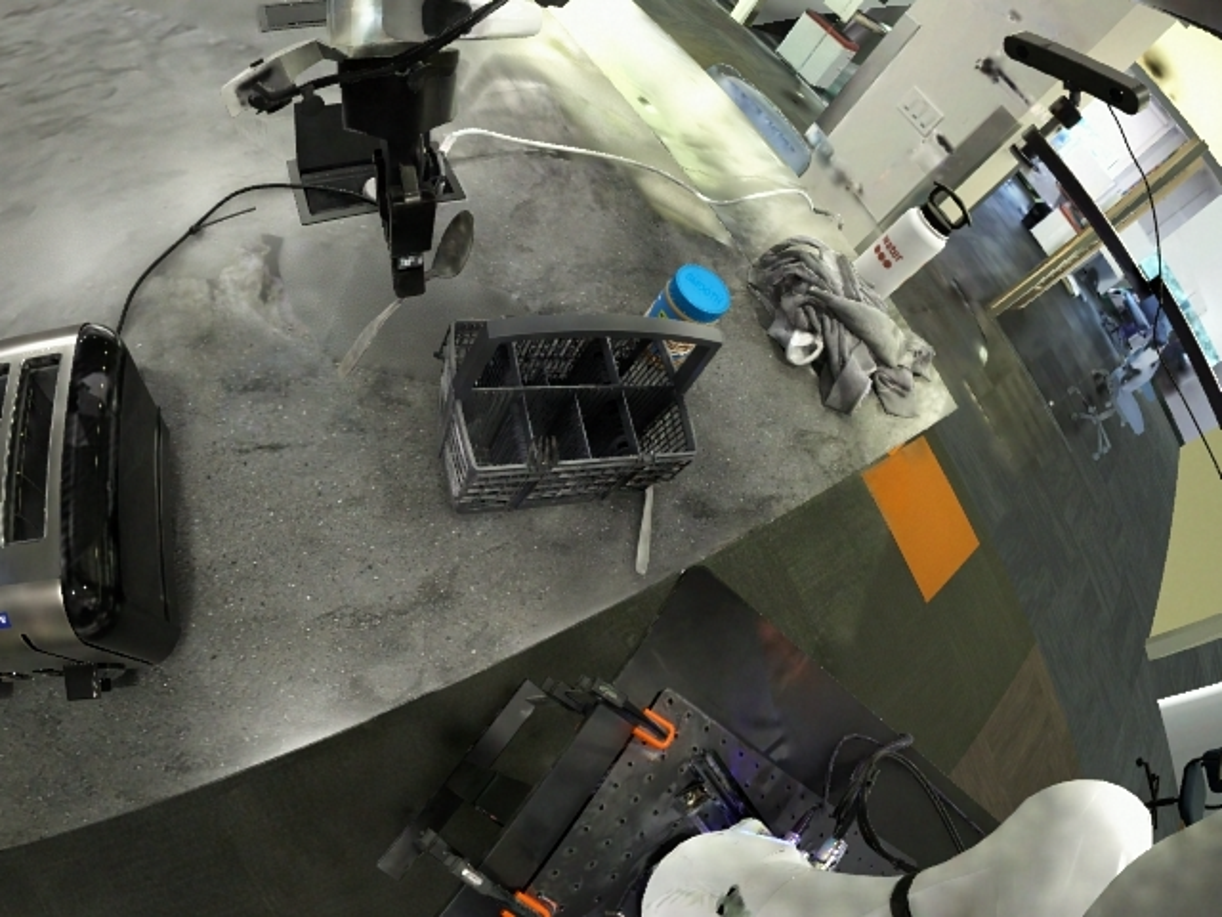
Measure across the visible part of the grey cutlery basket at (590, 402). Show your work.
Real size ≈ 24.2 cm
Edges: (437, 417), (689, 407)
Size in the image = √((689 − 437)² + (417 − 407)²) = 252 px
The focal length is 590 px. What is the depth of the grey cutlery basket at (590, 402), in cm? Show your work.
Depth = focal length × real size ÷ size in the image = 590 × 24.2 ÷ 252 = 56.7 cm
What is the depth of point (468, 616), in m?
0.521
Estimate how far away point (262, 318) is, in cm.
55.2
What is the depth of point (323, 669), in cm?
44.7
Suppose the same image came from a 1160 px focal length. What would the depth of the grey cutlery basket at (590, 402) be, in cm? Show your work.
Depth = focal length × real size ÷ size in the image = 1160 × 24.2 ÷ 252 = 111.4 cm
